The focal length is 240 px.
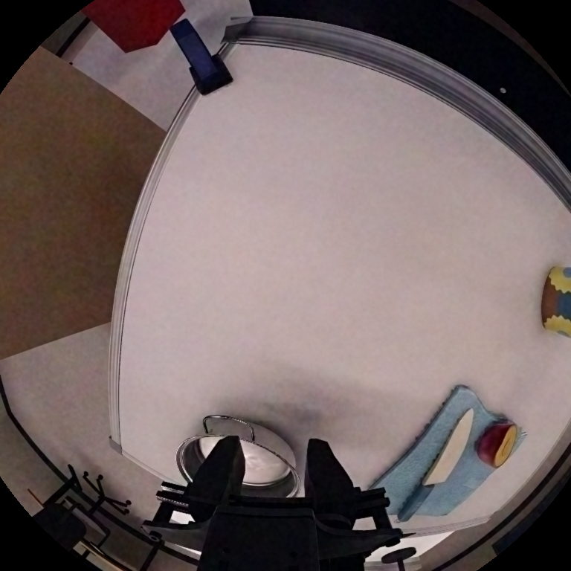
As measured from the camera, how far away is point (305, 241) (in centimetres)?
14.0

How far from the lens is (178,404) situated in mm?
162

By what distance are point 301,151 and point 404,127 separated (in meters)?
0.077

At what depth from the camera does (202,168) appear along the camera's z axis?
14.1cm

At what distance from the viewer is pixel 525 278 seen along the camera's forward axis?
12.4 cm

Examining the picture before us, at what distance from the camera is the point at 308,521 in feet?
0.129

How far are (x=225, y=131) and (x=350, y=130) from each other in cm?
8.5

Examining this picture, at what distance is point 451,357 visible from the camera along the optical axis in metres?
0.137

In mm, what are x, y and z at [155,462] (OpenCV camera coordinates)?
(-139, 190, 176)

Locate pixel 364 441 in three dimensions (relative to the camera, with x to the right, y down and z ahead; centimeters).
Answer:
(6.2, 12.2, 15.0)

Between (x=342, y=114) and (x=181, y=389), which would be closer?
(x=342, y=114)

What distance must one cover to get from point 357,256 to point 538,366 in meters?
0.231

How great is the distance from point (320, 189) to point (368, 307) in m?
0.079

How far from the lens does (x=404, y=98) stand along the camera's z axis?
12.1cm

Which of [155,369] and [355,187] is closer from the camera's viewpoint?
[355,187]

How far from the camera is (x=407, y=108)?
12.2 cm
